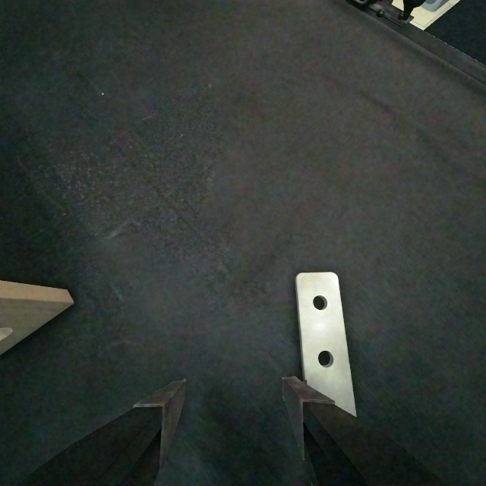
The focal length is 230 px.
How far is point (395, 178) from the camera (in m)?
0.20
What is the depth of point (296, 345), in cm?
15.8
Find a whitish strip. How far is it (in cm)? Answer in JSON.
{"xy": [327, 336], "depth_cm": 15.3}
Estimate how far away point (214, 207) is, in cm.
19.1
